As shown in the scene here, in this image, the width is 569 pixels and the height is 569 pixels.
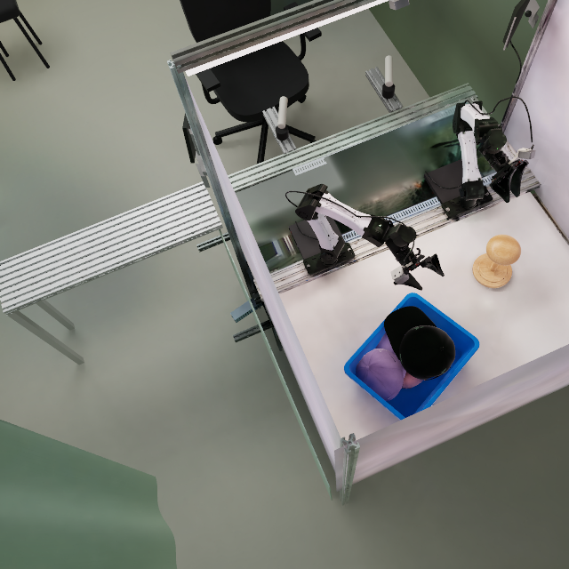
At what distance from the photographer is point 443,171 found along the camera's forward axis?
243.8 cm

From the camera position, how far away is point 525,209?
2353mm

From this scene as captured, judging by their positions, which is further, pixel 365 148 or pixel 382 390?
pixel 365 148

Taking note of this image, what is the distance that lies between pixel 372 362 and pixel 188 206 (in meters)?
1.058

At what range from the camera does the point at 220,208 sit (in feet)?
7.095

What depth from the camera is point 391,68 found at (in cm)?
261.4

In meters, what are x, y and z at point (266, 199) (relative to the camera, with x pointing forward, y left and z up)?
(2.486, 0.078, 0.362)

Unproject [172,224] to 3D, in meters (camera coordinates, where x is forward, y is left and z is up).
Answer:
(2.468, 0.475, 0.254)

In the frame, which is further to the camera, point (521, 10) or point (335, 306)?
point (335, 306)

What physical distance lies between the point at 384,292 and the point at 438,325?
0.820ft

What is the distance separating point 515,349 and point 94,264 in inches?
66.31

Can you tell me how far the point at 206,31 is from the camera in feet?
9.848

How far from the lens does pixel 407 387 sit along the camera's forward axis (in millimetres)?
2066

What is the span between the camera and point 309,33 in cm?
293.0

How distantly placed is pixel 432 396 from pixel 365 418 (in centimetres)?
25.7

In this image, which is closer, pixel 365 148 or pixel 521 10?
pixel 521 10

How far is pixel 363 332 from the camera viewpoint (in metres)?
2.200

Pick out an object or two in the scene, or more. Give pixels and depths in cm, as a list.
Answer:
- wooden hat stand (500, 272): 223.2 cm
- black hat (430, 356): 193.2 cm
